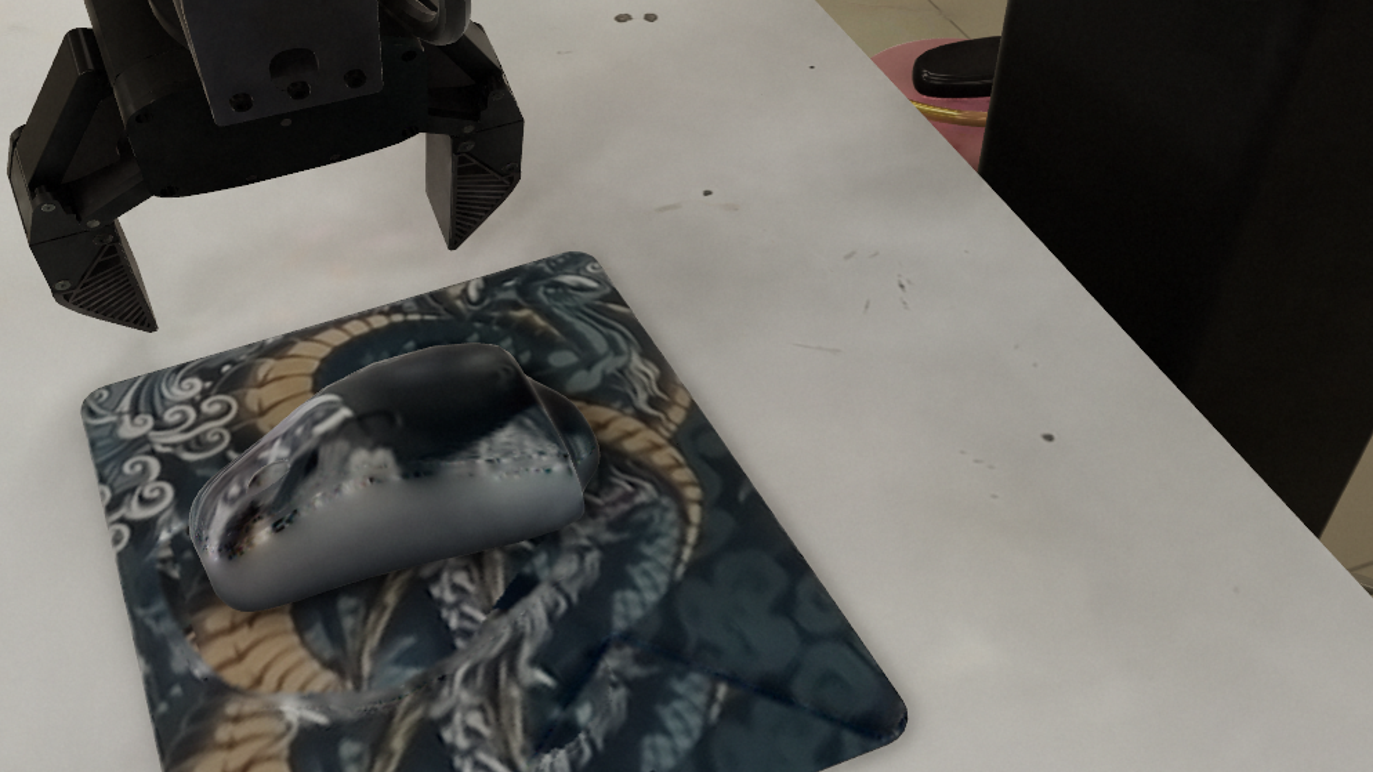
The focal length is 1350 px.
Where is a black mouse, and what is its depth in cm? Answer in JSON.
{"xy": [391, 468], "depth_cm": 38.1}
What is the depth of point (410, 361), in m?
0.41
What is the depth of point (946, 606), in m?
0.39
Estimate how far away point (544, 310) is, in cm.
48.0
